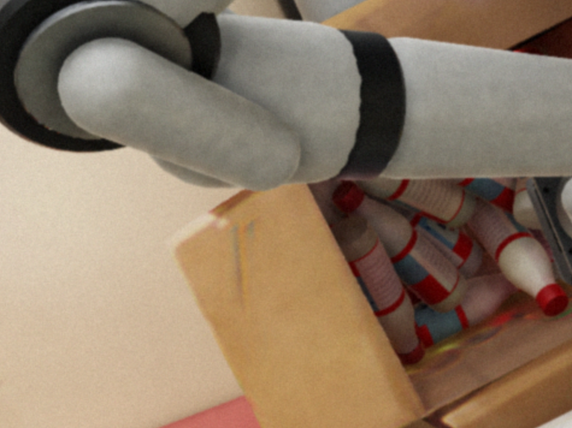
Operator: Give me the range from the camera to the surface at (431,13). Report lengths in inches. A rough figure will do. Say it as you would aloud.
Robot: forty-four inches
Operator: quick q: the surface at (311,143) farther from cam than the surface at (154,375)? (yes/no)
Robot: no
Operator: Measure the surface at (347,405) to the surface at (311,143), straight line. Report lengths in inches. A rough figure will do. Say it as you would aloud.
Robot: twenty-two inches
